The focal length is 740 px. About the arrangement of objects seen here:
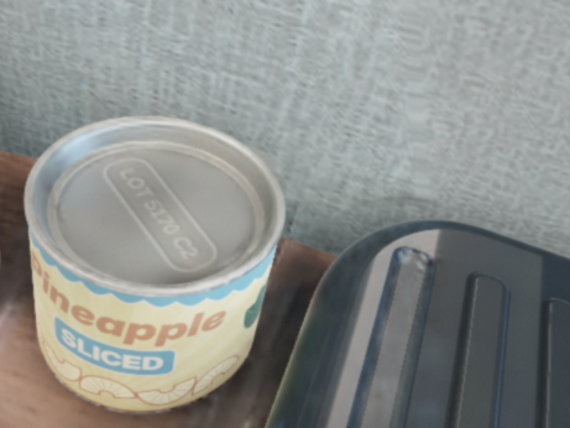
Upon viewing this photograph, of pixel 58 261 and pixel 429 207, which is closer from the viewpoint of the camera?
pixel 58 261

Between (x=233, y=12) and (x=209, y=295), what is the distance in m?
0.092

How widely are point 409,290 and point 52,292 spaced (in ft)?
0.310

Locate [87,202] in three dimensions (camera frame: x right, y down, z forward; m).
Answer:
(-0.052, -0.003, 0.202)

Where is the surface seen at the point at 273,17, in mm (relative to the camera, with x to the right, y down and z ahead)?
(-3, -59, 224)

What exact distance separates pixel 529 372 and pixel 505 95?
8.2cm

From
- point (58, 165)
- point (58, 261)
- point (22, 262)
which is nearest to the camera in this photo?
point (58, 261)

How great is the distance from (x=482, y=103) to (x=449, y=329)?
0.071 m

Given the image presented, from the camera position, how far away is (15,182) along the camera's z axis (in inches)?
10.65

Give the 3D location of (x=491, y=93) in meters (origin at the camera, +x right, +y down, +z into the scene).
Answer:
(0.062, -0.036, 0.219)

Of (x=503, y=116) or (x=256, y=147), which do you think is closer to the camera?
(x=503, y=116)

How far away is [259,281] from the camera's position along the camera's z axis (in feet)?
0.655

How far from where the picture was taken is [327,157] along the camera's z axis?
0.831ft

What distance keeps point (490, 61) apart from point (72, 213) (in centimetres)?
12.4

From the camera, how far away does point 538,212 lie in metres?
0.242

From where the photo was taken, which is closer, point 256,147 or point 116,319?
point 116,319

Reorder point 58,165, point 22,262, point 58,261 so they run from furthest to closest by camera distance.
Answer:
point 22,262, point 58,165, point 58,261

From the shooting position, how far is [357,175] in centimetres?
25.4

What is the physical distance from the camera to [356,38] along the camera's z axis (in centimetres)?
22.0

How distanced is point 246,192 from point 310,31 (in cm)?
5.3

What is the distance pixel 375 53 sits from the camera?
0.222 metres

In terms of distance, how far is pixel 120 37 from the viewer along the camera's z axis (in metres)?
0.246

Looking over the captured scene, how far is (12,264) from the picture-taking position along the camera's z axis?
0.245 meters
